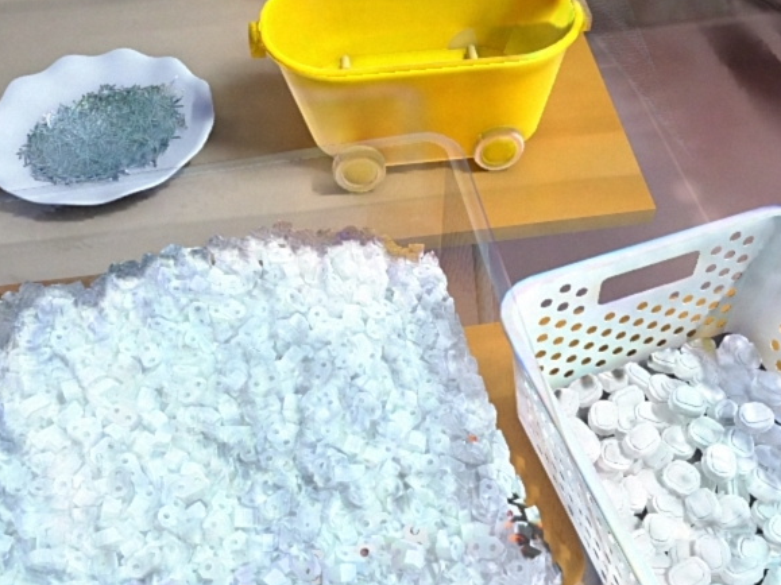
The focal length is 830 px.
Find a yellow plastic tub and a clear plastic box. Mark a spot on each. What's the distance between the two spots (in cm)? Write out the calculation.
Yellow plastic tub: at (364, 26), depth ≈ 69.5 cm
Clear plastic box: at (406, 205), depth ≈ 52.2 cm
Difference in the image plane ≈ 18.4 cm
Depth difference = 69.5 - 52.2 = 17.3 cm
Distance = √(difference in the image plane² + depth difference²) = √(18.4² + 17.3²) = 25.3 cm
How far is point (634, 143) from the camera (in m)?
1.436
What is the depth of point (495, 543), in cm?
38.6
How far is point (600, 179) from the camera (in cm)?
66.6
